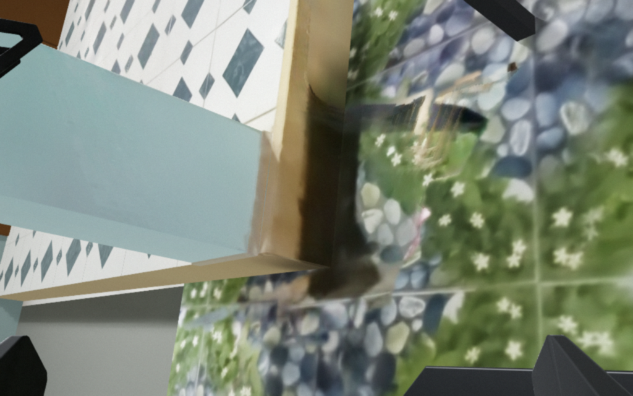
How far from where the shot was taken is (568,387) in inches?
3.80

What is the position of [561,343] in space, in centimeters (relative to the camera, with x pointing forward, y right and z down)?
(10.1, 4.5, 2.7)

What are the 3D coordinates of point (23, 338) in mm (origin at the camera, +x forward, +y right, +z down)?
(104, -55, 26)

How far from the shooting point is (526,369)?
1.785 ft

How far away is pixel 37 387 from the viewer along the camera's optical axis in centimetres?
10.9

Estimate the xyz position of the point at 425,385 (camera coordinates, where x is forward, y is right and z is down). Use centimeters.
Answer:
(63.1, 12.5, 21.4)

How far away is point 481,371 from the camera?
0.581 m

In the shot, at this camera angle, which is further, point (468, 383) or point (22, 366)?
point (468, 383)

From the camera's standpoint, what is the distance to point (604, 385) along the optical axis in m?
0.089

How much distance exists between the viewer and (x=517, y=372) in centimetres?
55.0

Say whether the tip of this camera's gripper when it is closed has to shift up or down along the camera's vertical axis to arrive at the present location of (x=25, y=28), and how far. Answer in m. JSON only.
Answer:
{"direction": "up", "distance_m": 0.169}

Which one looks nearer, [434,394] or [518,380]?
[518,380]

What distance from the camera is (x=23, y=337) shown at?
0.104 m

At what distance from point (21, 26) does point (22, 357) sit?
16.68 inches

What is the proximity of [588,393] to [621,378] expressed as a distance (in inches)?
18.21

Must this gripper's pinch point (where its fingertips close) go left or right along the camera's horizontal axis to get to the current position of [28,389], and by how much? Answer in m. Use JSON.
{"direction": "left", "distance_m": 0.050}

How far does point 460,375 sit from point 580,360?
0.541 metres

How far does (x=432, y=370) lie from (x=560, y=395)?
56.0cm

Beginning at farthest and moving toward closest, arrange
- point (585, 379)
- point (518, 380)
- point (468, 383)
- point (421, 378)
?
point (421, 378), point (468, 383), point (518, 380), point (585, 379)

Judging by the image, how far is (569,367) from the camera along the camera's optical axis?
3.79 inches

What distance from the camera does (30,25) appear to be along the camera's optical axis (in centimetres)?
45.1

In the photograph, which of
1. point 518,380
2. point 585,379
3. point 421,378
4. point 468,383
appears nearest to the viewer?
point 585,379

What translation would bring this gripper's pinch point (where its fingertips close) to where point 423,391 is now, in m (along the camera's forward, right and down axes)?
(0.522, 0.128, 0.191)

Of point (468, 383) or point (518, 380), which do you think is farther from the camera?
point (468, 383)

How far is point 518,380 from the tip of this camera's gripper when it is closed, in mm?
507

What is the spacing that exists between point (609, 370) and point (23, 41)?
1.875 ft
